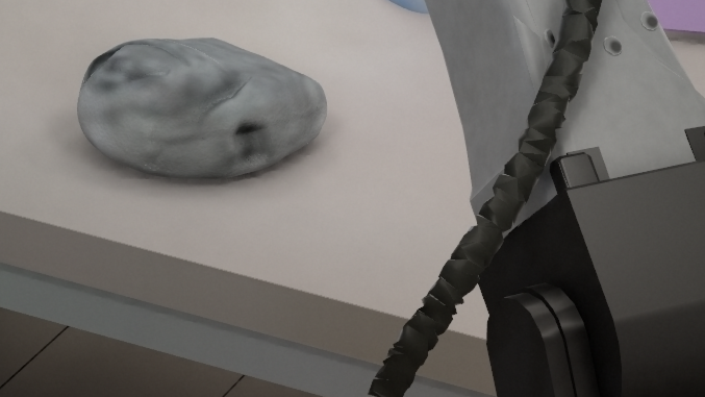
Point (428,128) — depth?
approximately 1.3 m
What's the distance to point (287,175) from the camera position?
approximately 1.2 m
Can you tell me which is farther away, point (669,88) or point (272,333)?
point (272,333)
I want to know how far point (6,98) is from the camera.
approximately 1.3 m
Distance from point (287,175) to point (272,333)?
approximately 0.1 m
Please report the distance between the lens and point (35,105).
approximately 1.3 m
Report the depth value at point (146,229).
approximately 1.2 m
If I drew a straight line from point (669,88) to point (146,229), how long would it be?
approximately 0.3 m
